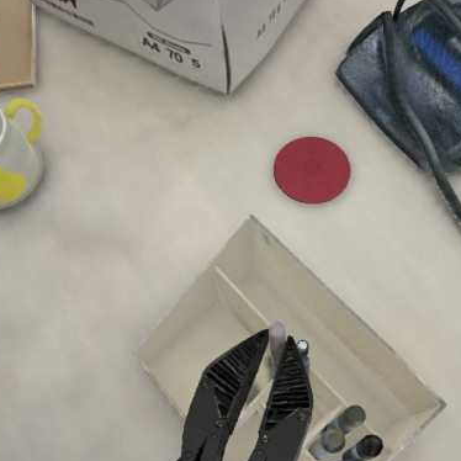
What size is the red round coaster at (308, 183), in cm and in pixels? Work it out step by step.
True span ≈ 9.1 cm
Opposite edges: (273, 170), (350, 170)
Span in pixels = 350 - 273 = 77 px
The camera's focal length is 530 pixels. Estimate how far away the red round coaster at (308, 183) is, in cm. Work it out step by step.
Distance = focal length * true span / span in pixels = 530 * 9.1 / 77 = 62.6 cm
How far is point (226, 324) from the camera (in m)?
0.558
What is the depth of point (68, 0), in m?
0.668
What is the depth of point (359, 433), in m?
0.457
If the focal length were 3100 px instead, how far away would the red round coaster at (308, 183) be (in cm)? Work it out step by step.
Distance = focal length * true span / span in pixels = 3100 * 9.1 / 77 = 366.4 cm
